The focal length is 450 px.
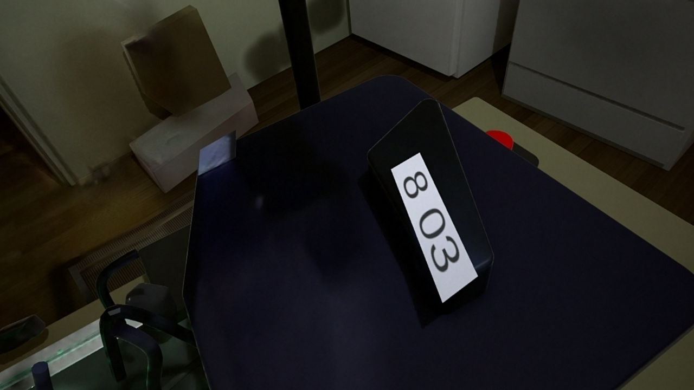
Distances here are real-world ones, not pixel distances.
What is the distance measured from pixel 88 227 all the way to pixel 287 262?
5.736 ft

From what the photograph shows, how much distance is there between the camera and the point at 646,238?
0.54 meters

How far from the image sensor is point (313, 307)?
34.9cm

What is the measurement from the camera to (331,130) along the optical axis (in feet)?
1.63

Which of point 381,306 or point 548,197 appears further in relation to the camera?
point 548,197

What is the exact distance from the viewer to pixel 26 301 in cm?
160.0

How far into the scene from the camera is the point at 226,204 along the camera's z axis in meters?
0.43

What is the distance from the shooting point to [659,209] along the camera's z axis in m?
0.56

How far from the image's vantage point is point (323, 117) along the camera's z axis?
0.52 meters

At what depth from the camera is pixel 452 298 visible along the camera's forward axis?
319 mm

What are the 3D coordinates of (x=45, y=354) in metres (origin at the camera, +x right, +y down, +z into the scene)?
(-0.316, 0.168, 0.473)

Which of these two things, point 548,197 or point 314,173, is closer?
point 548,197

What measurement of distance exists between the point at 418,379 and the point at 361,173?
0.677 ft

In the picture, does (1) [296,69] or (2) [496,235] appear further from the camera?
(1) [296,69]

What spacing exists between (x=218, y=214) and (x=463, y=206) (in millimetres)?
227

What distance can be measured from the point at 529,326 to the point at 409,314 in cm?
8.6

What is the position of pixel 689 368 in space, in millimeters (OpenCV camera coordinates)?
(330, 167, 434)

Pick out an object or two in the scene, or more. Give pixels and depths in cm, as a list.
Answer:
- black wedge-shaped block (419, 161): 38.6 cm
